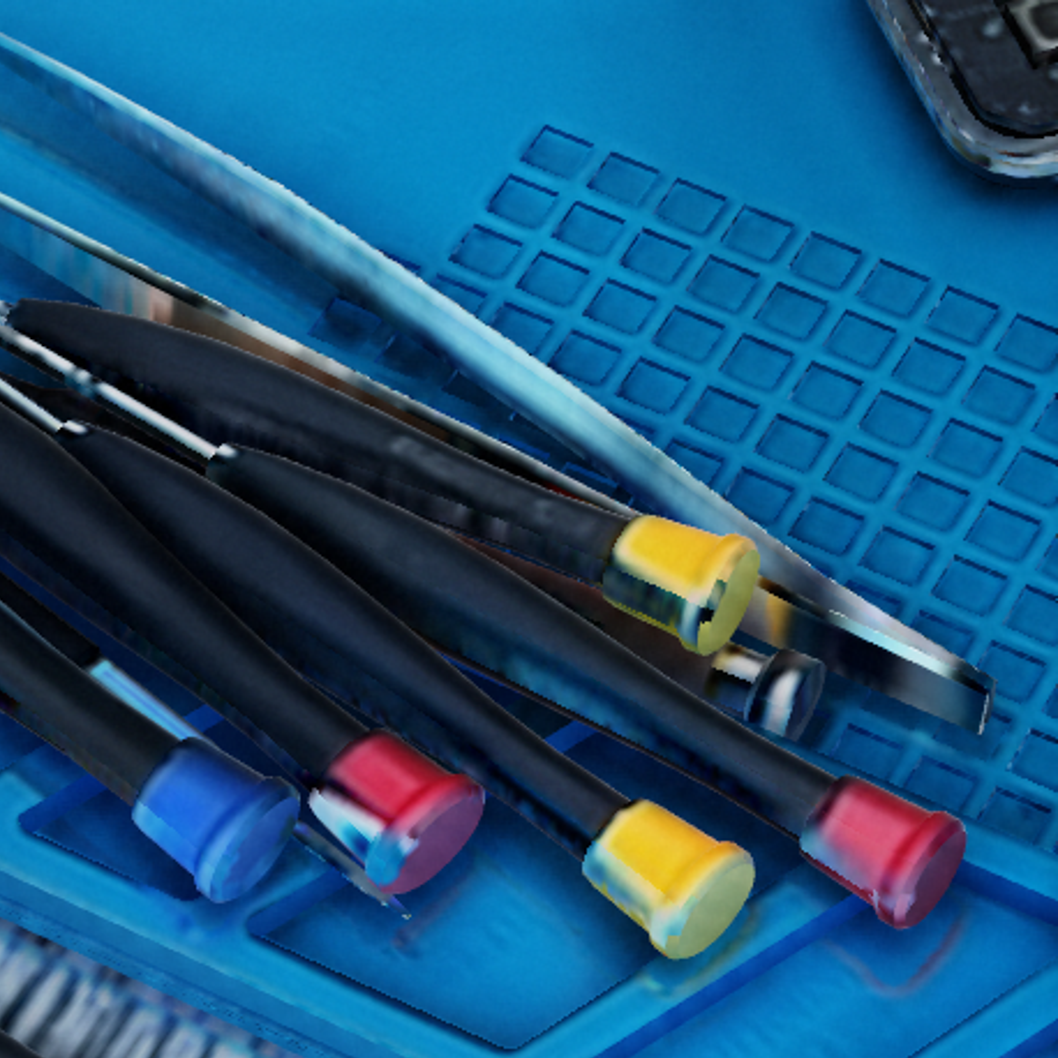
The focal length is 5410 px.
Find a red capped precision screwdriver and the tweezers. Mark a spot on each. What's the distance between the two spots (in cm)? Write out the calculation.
Red capped precision screwdriver: pixel (167, 624), depth ≈ 53.3 cm
Tweezers: pixel (839, 638), depth ≈ 54.0 cm
Difference in the image plane ≈ 6.7 cm
Depth difference = 54.0 − 53.3 = 0.7 cm
Straight-line distance = √(difference in the image plane² + depth difference²) = √(6.7² + 0.7²) = 6.7 cm
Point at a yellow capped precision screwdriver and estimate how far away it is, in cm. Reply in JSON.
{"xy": [368, 661], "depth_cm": 52.9}
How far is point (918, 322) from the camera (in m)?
0.572
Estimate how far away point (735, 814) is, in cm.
53.4
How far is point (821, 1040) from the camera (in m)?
0.518
